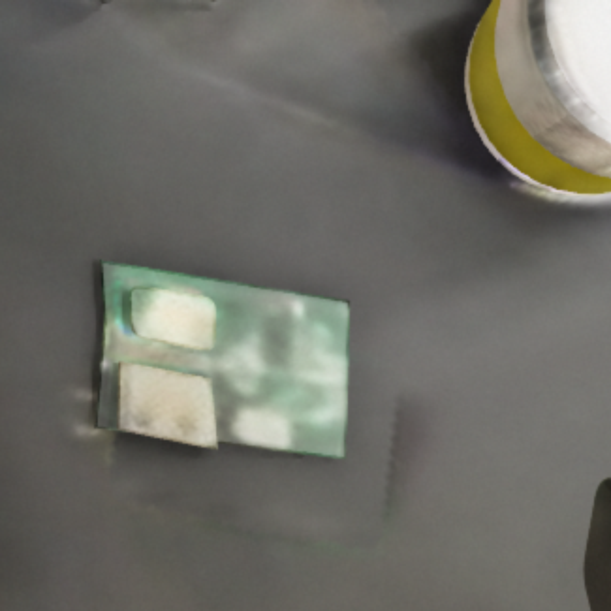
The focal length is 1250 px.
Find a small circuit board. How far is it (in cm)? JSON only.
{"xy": [279, 350], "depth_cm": 18.5}
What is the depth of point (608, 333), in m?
0.185
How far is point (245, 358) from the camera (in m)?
0.185
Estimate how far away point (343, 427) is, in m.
0.185
